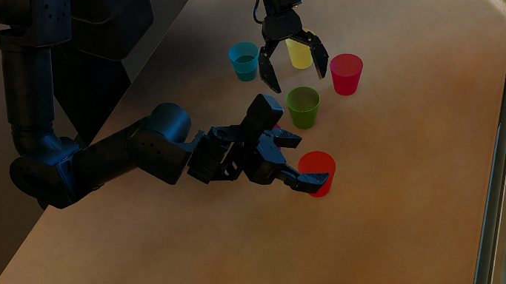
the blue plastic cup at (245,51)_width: 0.2 feet
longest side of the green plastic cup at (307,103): 0.3 feet
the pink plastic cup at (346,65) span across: 0.2 feet
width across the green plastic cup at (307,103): 0.2 feet
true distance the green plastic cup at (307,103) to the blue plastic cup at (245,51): 0.8 feet
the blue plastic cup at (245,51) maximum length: 0.3 feet
